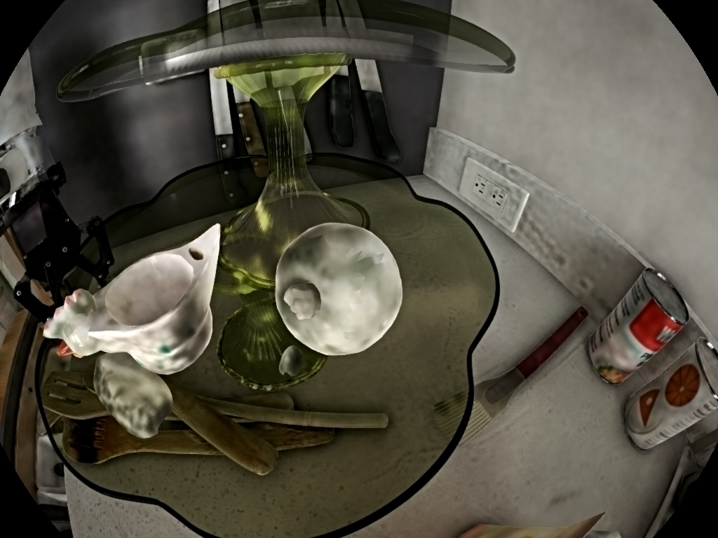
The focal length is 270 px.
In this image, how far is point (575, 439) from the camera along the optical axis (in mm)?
163

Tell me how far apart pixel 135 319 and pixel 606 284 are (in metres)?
0.433

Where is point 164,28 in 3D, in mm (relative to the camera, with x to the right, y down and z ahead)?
(-243, -301, 184)

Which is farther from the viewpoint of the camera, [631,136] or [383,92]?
[383,92]

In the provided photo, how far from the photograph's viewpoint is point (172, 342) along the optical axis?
82 millimetres

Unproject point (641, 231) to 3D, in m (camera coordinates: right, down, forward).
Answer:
(0.331, -0.044, 0.197)

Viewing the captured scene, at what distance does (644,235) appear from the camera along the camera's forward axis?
0.640 ft

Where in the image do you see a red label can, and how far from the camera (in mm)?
(656,319), 140 mm

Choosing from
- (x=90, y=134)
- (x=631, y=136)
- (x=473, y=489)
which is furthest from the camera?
(x=90, y=134)

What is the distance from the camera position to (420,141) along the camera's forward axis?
0.479 m

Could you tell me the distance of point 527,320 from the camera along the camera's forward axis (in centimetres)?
26.8

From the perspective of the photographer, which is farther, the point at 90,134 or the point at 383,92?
the point at 383,92

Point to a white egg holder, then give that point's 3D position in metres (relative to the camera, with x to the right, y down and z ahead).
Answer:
[125,311], at (-0.101, 0.018, 0.088)

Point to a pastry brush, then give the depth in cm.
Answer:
(493, 394), 19.8 cm

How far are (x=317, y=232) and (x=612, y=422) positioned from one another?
33.4cm

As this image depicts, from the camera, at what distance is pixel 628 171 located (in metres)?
0.194

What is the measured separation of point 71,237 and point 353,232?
31.0 centimetres

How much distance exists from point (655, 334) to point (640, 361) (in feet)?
0.136

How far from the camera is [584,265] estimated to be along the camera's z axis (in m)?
0.271

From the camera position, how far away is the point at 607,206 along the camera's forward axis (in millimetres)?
235
